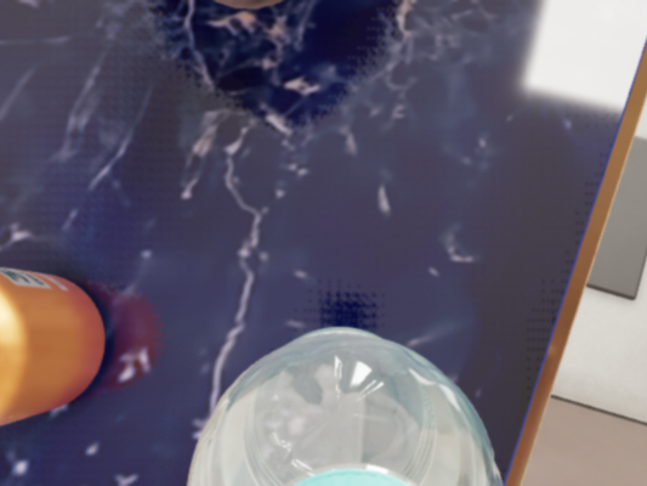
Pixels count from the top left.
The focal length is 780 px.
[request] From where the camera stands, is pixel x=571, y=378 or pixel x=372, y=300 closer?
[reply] Pixel x=372, y=300
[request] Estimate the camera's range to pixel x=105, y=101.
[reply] 40.0 centimetres
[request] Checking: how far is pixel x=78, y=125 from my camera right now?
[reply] 39.9 centimetres
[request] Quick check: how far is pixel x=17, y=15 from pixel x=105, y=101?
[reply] 6.5 centimetres
